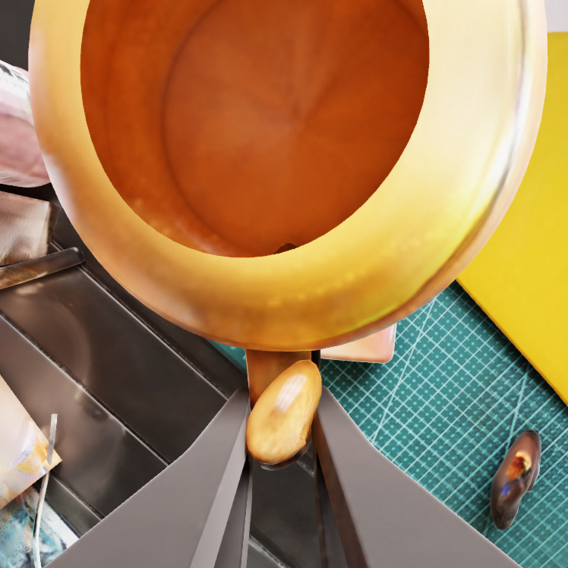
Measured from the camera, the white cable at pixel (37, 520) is 11.5 inches away.
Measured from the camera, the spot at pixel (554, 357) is 10.6 inches away.
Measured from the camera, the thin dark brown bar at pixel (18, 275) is 11.8 inches away.
